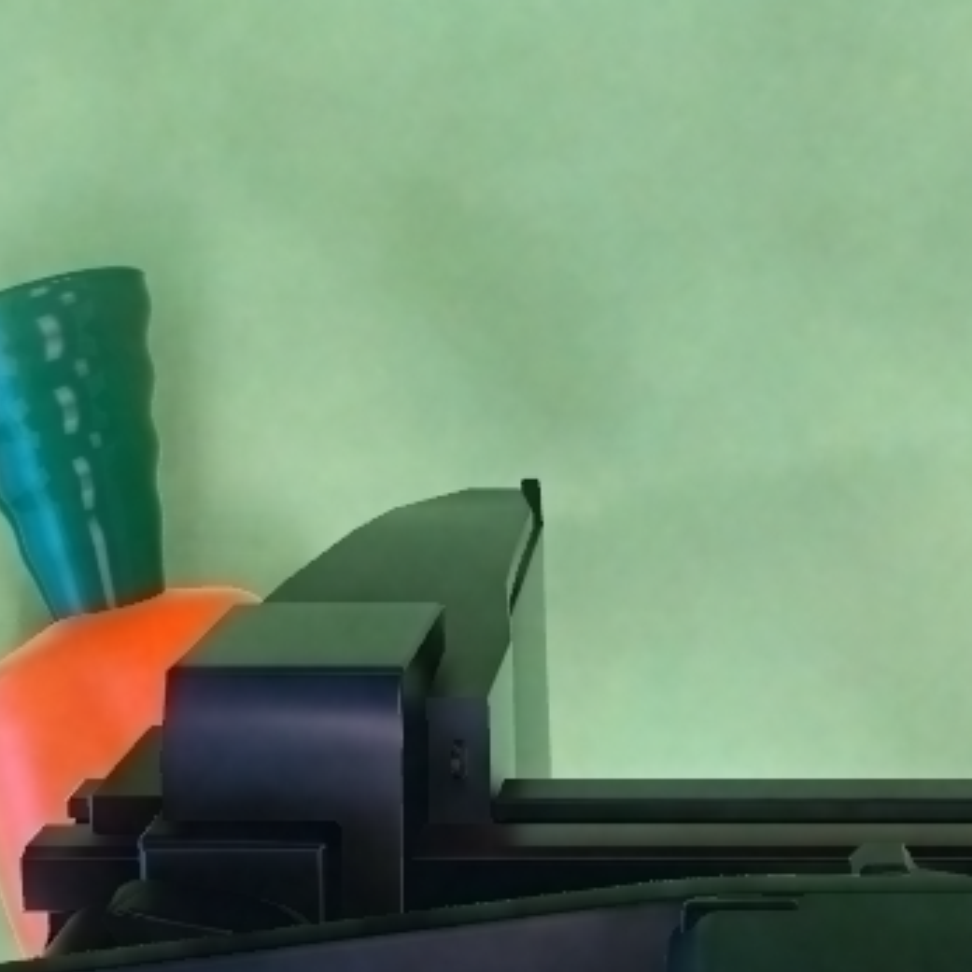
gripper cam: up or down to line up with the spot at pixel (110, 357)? Up.
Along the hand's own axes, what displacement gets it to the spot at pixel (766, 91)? Left by 10 mm, up by 41 mm and forward by 59 mm.
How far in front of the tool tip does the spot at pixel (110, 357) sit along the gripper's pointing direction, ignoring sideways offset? Roughly 24 mm.
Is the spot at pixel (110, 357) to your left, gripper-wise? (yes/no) Yes.
